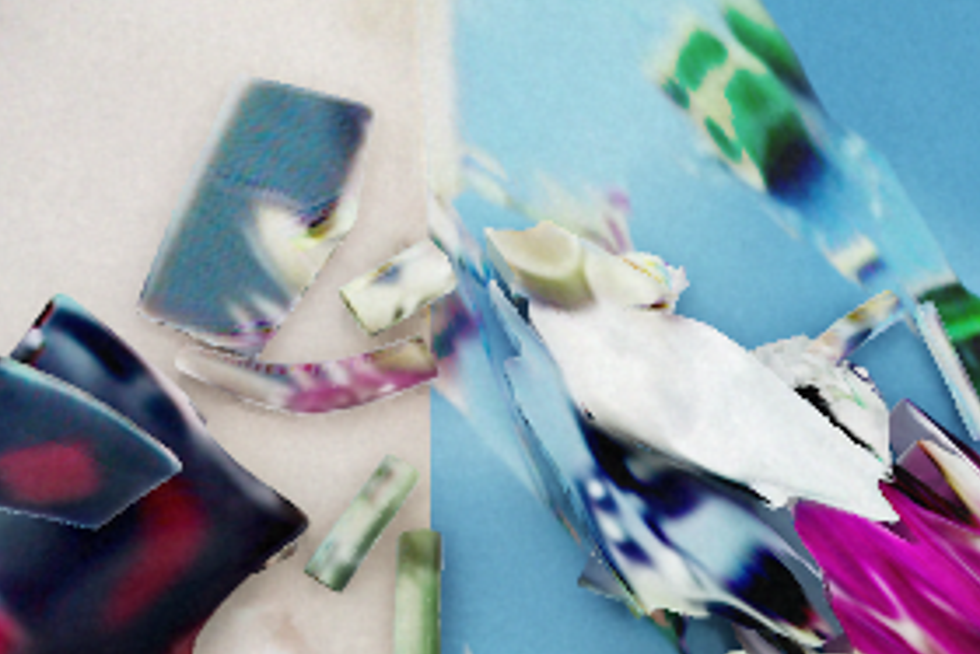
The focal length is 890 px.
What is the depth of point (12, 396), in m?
0.238
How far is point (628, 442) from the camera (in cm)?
37.9
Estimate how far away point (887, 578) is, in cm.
33.2
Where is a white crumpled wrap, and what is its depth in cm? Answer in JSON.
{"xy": [708, 410], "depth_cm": 37.1}
